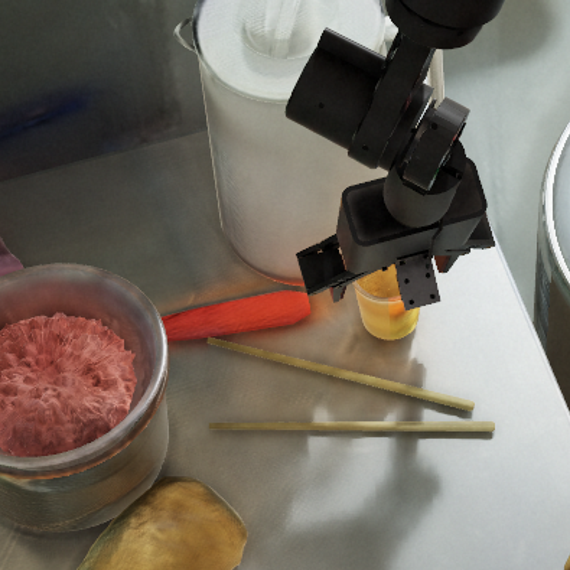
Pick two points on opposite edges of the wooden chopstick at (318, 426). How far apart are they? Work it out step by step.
Physical span ≈ 22.3 cm
Edges: (209, 426), (494, 426)
Span in the image = 494 - 209 = 285 px
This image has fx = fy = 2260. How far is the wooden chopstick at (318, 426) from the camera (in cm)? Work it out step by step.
Depth = focal length × physical span / span in the image = 2260 × 22.3 / 285 = 176.8 cm
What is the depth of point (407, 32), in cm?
132.9
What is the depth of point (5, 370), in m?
1.70
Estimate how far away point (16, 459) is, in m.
1.62
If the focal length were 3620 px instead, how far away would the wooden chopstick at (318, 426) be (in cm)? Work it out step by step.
Depth = focal length × physical span / span in the image = 3620 × 22.3 / 285 = 283.2 cm
